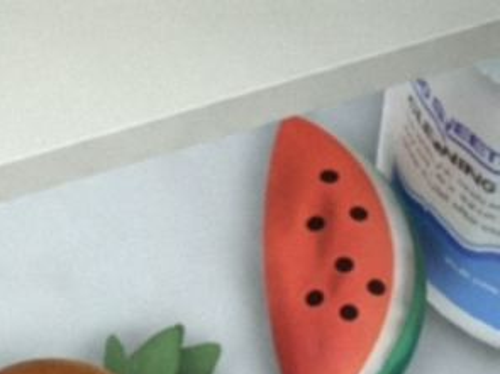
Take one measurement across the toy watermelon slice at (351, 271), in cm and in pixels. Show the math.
Physical size ≈ 5.5 cm
Edges: (264, 283), (423, 263)
Size in the image = sqrt((423 - 264)^2 + (283 - 263)^2) = 160 px
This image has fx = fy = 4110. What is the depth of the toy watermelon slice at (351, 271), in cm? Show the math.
Distance from the camera = focal length * physical size / size in the image = 4110 * 5.5 / 160 = 141.3 cm
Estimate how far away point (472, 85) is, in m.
1.35
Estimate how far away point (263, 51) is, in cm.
111.4
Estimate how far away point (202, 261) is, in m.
1.46
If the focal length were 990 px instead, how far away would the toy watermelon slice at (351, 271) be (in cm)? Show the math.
Distance from the camera = focal length * physical size / size in the image = 990 * 5.5 / 160 = 34.0 cm
